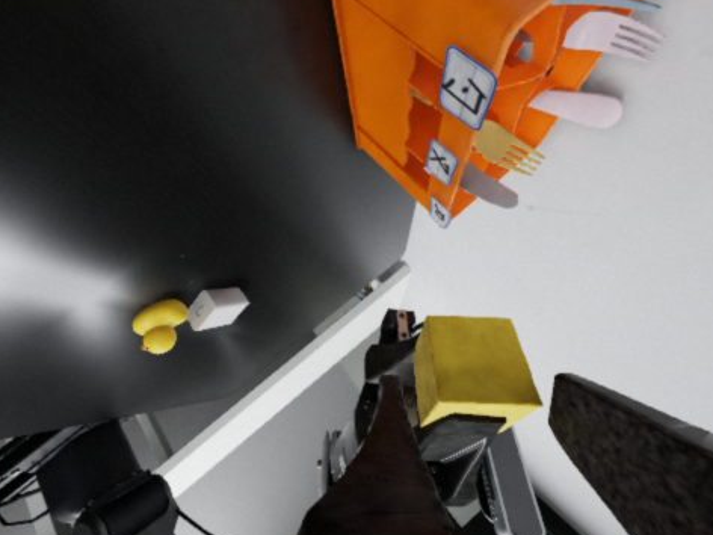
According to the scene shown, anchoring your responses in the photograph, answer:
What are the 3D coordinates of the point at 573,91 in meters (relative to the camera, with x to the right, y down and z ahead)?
(0.168, -0.137, 0.250)

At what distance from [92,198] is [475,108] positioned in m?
0.230

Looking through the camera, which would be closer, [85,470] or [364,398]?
[364,398]

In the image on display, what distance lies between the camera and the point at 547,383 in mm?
736

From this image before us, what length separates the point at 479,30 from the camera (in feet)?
0.435

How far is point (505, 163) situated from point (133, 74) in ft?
0.802

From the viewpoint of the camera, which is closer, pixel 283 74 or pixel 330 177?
pixel 283 74

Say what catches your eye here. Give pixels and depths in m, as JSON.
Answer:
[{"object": "white pink fork", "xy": [589, 37], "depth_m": 0.214}, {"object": "yellow cube", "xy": [473, 375], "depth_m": 0.113}, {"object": "yellow rubber duck", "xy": [150, 318], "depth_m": 0.304}, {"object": "pale pink knife", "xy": [583, 103], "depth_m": 0.248}, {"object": "white charger plug", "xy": [225, 312], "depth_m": 0.366}, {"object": "yellow fork", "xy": [488, 135], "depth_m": 0.246}]

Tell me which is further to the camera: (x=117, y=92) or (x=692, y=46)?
(x=692, y=46)

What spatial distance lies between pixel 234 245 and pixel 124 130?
16.3 centimetres

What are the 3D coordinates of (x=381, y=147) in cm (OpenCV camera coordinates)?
(2.3, -11.2, 29.5)

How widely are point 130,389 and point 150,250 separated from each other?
27.3 centimetres

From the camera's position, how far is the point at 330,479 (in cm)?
28.6

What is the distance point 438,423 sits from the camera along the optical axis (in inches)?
4.71

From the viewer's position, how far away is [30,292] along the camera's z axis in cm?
21.4

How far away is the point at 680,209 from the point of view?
0.260m

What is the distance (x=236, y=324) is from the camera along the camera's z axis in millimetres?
487

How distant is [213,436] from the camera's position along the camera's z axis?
3.078 ft
